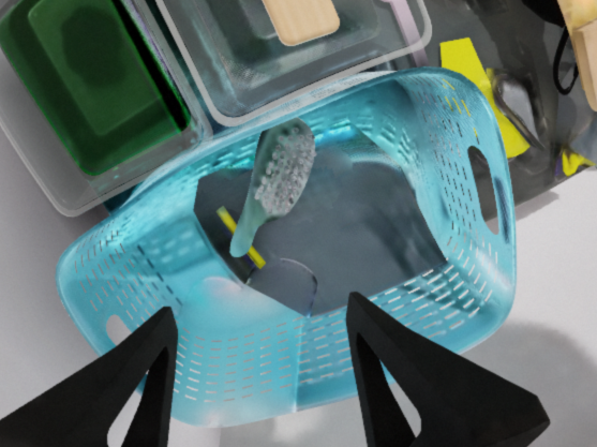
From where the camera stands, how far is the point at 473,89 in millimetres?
130

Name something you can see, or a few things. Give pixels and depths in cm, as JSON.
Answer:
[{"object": "wooden brush", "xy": [290, 13], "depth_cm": 16.3}, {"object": "scrub brush", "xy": [278, 152], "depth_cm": 20.8}, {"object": "green rectangular container", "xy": [78, 38], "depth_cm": 16.4}]

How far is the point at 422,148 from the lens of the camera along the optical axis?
230 mm

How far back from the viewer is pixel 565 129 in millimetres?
225

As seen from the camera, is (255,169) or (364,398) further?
(255,169)

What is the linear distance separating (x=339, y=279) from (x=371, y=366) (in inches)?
6.03

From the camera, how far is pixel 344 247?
9.82 inches

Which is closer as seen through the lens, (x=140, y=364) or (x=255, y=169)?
(x=140, y=364)

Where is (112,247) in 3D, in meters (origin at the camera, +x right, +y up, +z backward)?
(-0.138, -0.016, -0.220)

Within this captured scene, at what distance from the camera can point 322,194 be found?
0.755 ft

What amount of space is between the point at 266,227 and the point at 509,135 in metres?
0.200

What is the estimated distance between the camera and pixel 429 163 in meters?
0.235

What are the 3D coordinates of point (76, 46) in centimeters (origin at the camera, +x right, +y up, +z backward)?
(-14.3, 12.2, -16.6)

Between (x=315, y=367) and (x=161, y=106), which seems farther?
(x=315, y=367)

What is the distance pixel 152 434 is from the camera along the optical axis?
8.2 cm

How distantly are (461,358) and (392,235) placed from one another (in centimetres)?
18.4

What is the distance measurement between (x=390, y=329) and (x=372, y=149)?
0.160 m

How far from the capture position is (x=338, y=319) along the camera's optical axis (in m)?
0.262
